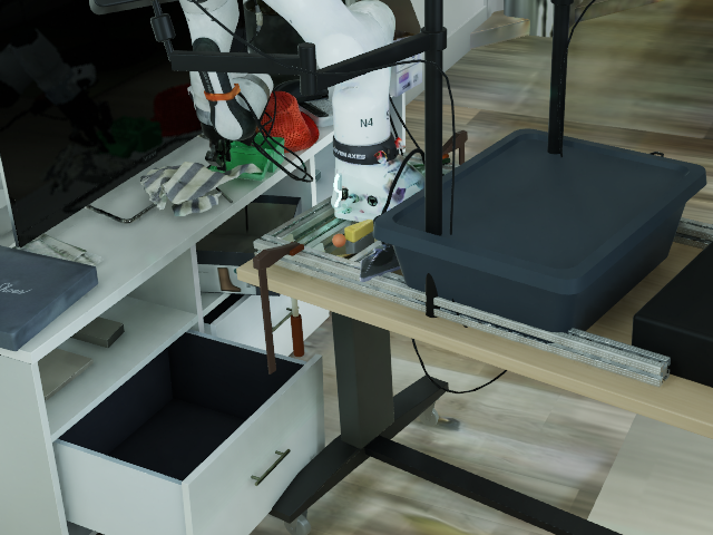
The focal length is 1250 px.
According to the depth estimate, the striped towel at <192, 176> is 283 cm from the camera.
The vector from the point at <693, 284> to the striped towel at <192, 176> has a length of 123 cm.
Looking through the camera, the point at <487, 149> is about 240 cm away.
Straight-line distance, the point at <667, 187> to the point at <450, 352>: 128 cm.
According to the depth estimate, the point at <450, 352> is 342 cm from the camera.
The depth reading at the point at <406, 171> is 243 cm.
